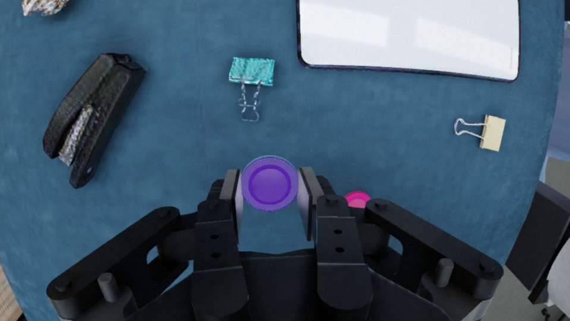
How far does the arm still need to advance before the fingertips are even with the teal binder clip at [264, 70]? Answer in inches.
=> Around 3.5 in to go.
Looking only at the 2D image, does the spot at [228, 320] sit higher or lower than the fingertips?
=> In the 2D image, the spot at [228, 320] appears lower than the fingertips.
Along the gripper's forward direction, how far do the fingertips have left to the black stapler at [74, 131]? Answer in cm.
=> That'd be 8.5 cm.
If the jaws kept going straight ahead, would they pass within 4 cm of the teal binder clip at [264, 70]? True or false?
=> false
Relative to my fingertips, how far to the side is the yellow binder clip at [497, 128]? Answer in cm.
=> Best guess: 22.1 cm right.
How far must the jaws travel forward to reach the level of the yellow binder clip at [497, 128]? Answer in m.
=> The yellow binder clip at [497, 128]: 0.085 m.
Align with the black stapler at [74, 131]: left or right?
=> Left, that's it.
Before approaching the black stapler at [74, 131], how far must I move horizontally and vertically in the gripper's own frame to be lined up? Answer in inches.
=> Go 6.5 in left and 0.6 in up.
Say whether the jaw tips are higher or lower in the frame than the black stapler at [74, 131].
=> In the frame, the jaw tips appear lower than the black stapler at [74, 131].
